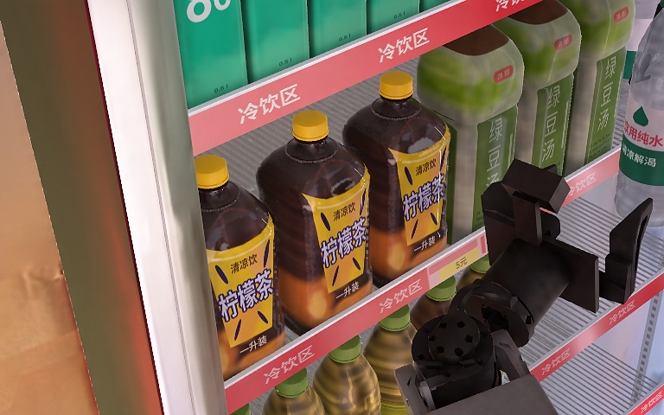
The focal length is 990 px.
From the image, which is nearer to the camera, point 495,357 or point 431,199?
point 495,357

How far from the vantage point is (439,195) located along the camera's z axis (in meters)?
0.899

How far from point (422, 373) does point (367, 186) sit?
0.565ft

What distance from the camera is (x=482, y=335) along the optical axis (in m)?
0.746

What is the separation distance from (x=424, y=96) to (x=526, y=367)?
0.291m

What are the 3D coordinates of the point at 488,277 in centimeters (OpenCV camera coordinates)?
(12.4, 5.5, 78.3)

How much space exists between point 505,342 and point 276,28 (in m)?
0.289

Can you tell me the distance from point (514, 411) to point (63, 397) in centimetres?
31.1

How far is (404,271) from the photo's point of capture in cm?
91.5

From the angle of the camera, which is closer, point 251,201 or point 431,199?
point 251,201

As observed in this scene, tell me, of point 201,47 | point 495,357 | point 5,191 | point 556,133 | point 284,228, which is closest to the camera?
point 5,191

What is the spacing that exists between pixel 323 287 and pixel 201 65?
0.860ft

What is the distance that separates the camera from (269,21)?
0.676 m

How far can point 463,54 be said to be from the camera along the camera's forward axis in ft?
2.858

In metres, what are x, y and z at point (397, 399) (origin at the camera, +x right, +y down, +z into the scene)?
(0.067, 0.195, 1.014)

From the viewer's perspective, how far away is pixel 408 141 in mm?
845

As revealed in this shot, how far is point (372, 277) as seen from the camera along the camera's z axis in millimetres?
891

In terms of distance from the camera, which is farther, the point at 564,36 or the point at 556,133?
the point at 556,133

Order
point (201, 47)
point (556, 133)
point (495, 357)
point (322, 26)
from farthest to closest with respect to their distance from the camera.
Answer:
point (556, 133)
point (495, 357)
point (322, 26)
point (201, 47)

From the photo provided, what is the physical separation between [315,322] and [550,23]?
0.350m

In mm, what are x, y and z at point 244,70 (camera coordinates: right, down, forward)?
(-60, -94, 681)

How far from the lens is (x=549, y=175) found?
29.03 inches

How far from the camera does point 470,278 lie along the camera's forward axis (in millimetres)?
1062
